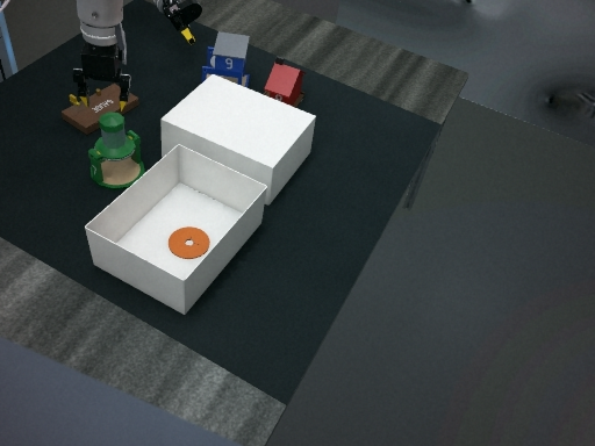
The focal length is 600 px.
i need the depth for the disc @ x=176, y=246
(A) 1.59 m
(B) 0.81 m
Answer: (A)
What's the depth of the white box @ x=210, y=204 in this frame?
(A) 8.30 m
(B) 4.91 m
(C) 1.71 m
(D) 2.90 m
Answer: (C)
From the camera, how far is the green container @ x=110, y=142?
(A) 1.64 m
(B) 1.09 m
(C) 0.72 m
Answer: (A)
